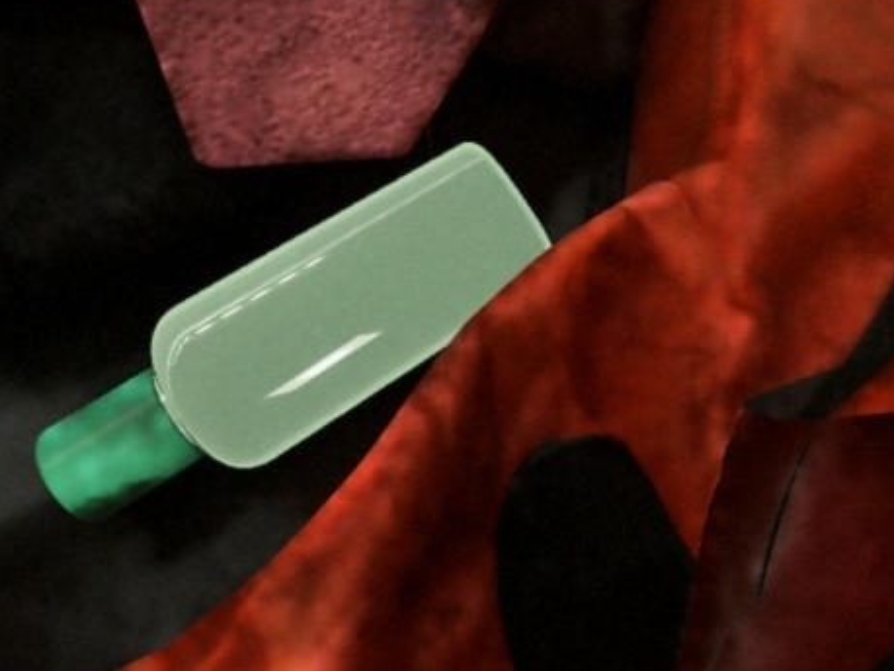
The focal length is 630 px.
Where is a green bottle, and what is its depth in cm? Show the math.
Position in the image: (221, 391)
Edges: (170, 417), (519, 193)
Apparent size = √((519 − 170)² + (417 − 193)²) = 415 px
Physical size ≈ 8.7 cm
Depth = focal length × physical size / apparent size = 630 × 8.7 / 415 = 13.2 cm
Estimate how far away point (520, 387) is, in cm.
10.7
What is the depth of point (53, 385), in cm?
14.9
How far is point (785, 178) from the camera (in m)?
0.118
